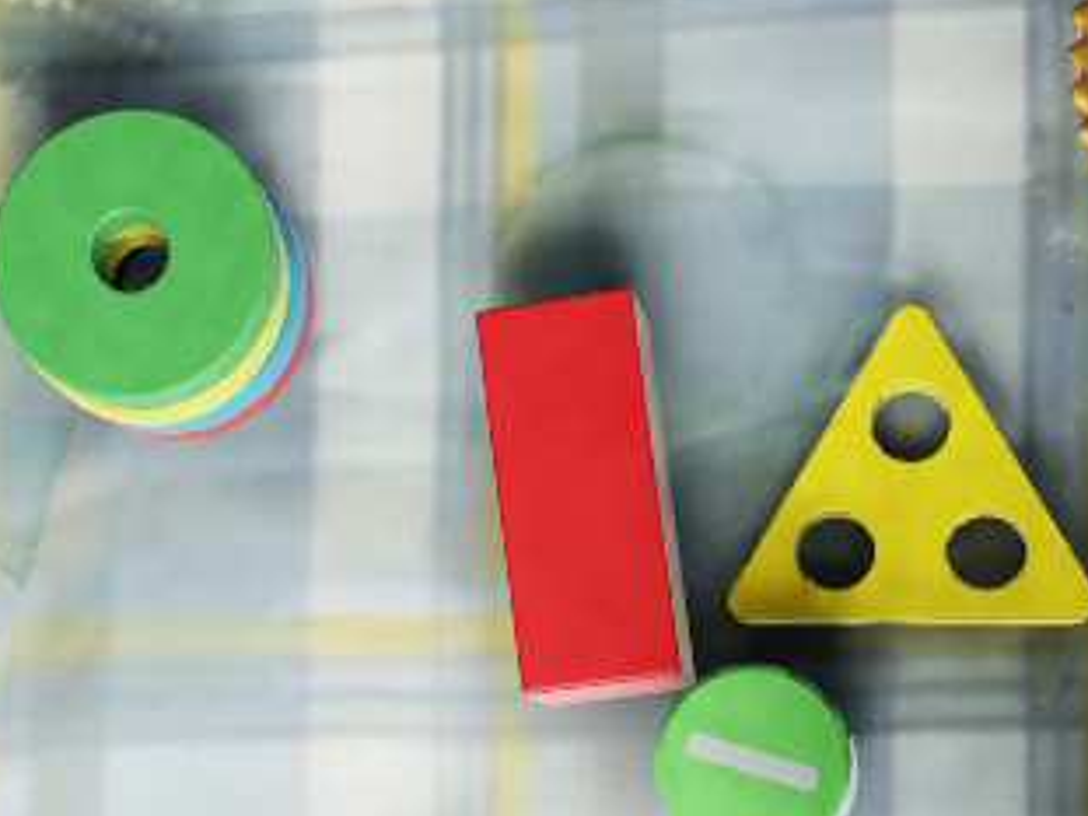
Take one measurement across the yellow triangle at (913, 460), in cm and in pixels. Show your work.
Real size ≈ 4.8 cm
Edges: (913, 305), (913, 623)
Size in the image = 623 − 305 = 318 px
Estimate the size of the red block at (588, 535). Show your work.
Real size ≈ 6.0 cm
Edges: (557, 298), (609, 696)
Size in the image = √((609 − 557)² + (696 − 298)²) = 401 px
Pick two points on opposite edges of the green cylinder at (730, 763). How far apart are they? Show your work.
Real size ≈ 2.8 cm
Edges: (654, 763), (856, 763)
Size in the image = 856 − 654 = 202 px
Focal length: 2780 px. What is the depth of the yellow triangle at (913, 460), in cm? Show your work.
Depth = focal length × real size / size in the image = 2780 × 4.8 / 318 = 42.0 cm
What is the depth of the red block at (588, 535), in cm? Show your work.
Depth = focal length × real size / size in the image = 2780 × 6.0 / 401 = 41.6 cm
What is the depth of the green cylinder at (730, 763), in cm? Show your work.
Depth = focal length × real size / size in the image = 2780 × 2.8 / 202 = 38.5 cm
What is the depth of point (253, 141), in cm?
45.1
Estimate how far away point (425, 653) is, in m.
0.44
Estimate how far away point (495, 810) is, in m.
0.43
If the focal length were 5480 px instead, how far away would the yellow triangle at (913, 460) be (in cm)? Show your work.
Depth = focal length × real size / size in the image = 5480 × 4.8 / 318 = 82.7 cm
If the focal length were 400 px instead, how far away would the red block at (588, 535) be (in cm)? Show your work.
Depth = focal length × real size / size in the image = 400 × 6.0 / 401 = 6.0 cm
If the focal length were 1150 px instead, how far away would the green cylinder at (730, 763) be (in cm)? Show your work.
Depth = focal length × real size / size in the image = 1150 × 2.8 / 202 = 15.9 cm
